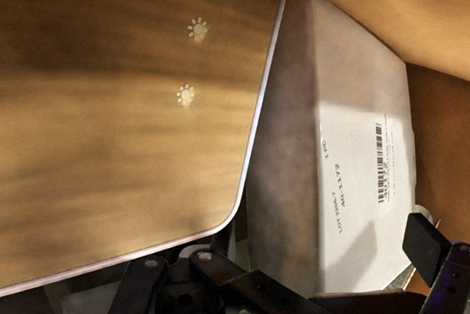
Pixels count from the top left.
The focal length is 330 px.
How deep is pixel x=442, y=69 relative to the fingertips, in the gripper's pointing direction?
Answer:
~2.5 inches
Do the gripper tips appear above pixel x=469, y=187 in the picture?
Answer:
no
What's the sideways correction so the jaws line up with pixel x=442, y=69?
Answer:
4.0 inches right
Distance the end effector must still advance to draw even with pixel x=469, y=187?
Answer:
~1.6 inches
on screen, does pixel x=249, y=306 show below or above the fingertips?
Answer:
below
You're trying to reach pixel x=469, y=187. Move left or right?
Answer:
right
